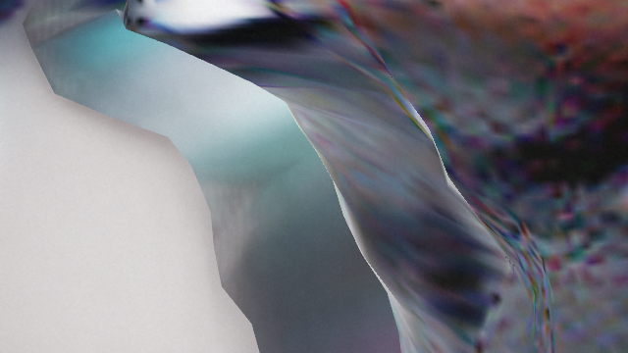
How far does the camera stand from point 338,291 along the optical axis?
45.8cm

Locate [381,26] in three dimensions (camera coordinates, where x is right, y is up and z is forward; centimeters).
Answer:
(1.7, 3.8, 56.4)

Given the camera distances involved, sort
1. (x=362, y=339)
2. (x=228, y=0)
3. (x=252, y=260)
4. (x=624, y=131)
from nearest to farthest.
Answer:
1. (x=362, y=339)
2. (x=252, y=260)
3. (x=624, y=131)
4. (x=228, y=0)

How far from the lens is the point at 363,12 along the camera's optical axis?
0.567m

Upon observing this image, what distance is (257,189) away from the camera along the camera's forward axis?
49.6 centimetres

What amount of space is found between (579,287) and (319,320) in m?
0.078

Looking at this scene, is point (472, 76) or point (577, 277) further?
point (472, 76)

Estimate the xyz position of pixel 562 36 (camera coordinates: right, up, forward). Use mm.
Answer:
(62, 35, 556)

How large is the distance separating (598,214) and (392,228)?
57mm

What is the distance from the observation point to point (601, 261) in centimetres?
51.5

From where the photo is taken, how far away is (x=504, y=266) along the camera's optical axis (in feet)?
1.643

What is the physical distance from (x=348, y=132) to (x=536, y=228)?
5.0cm

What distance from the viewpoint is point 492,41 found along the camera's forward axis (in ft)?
1.828

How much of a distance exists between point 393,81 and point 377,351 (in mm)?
123

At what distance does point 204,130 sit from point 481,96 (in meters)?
0.074

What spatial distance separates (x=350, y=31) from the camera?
0.563m

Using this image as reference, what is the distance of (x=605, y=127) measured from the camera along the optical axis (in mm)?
537

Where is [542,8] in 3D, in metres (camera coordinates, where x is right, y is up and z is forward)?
(0.058, 0.042, 0.562)

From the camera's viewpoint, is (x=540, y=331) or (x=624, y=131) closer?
(x=540, y=331)

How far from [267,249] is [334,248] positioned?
2.5 centimetres

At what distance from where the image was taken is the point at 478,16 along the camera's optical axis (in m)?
0.562

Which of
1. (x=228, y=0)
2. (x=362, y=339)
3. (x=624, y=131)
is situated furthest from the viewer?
(x=228, y=0)

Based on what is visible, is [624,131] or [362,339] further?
[624,131]
